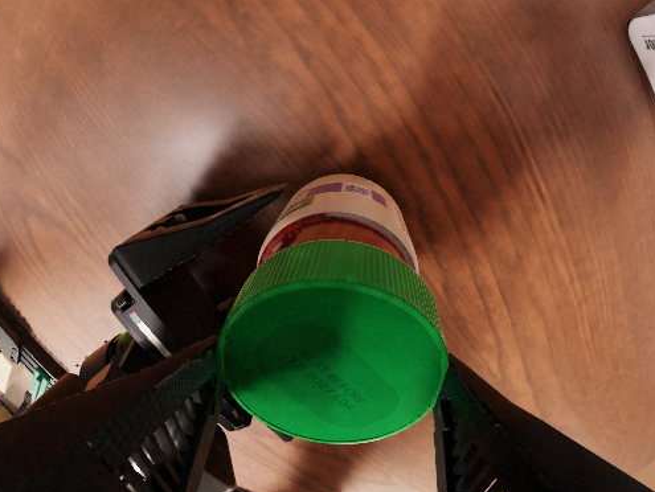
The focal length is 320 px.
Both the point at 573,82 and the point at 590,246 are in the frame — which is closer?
the point at 573,82

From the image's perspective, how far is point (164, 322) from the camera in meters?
0.132

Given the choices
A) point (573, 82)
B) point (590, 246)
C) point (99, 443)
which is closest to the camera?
point (99, 443)

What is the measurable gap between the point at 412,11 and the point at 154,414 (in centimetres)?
18.3

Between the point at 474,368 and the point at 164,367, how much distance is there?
8.80 inches

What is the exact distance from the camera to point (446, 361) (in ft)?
0.252

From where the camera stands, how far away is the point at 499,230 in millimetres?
170

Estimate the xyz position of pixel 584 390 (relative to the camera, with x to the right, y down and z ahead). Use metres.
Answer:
(0.254, 0.138, 0.224)

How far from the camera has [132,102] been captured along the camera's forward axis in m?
0.155

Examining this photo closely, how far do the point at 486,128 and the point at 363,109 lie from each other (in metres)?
0.065

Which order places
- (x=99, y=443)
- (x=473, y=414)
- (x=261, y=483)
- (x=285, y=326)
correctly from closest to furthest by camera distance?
(x=99, y=443) < (x=473, y=414) < (x=285, y=326) < (x=261, y=483)

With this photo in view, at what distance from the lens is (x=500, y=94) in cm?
13.9

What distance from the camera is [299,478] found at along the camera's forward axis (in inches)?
12.45

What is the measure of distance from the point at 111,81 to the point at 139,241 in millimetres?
116

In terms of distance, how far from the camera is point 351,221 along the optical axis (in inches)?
4.32

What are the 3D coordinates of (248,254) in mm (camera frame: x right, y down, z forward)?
(-48, 5, 191)

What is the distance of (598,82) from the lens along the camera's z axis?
0.124m

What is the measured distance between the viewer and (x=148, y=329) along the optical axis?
0.132 metres

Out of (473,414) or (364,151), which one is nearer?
(473,414)

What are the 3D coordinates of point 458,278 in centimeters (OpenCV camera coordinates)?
(8.0, 1.9, 18.6)

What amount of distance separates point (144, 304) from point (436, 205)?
15.4cm

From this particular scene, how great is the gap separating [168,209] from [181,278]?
4.7cm

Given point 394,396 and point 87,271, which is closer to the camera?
point 394,396
